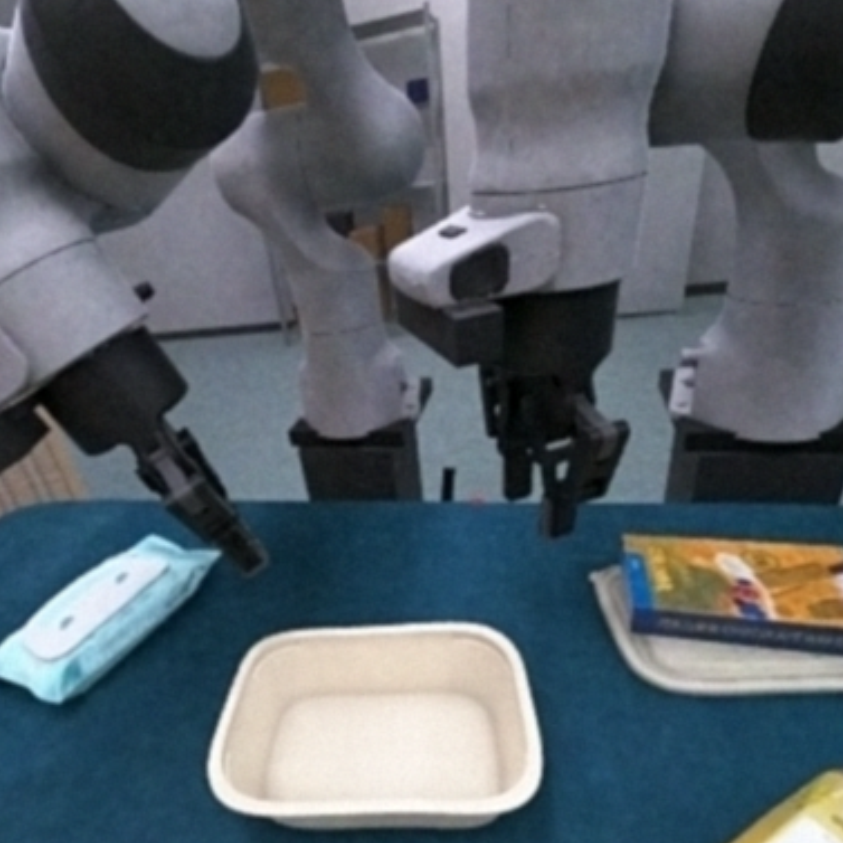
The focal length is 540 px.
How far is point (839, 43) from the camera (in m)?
0.218
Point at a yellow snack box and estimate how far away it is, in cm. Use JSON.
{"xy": [823, 600], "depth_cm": 37.0}
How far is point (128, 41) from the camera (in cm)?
21.6
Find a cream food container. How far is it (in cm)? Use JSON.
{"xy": [470, 732], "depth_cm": 35.9}
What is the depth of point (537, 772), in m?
0.280
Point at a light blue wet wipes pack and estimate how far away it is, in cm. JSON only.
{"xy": [159, 575], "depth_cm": 50.3}
